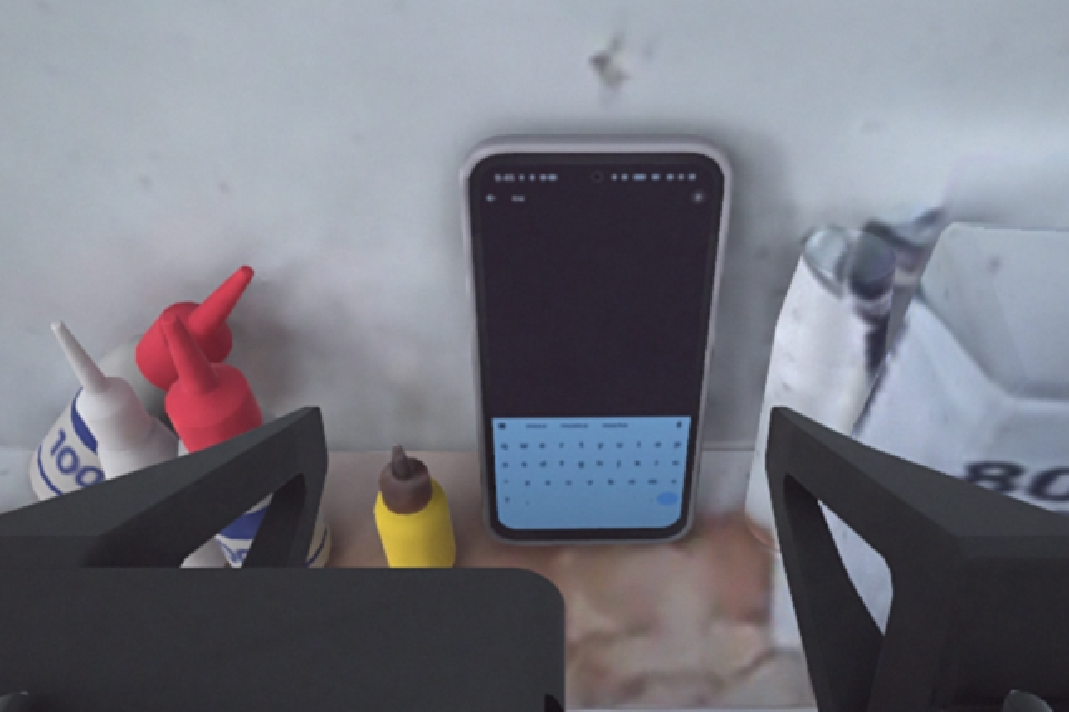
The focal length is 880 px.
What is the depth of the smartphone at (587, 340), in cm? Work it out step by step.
Real size ≈ 8.3 cm
Opposite edges: (469, 340), (715, 340)
Size in the image = 715 - 469 = 246 px
Depth = focal length · real size / size in the image = 880 · 8.3 / 246 = 29.7 cm
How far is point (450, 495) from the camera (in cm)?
36.9
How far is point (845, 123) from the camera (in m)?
0.264
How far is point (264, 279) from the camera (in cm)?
30.9
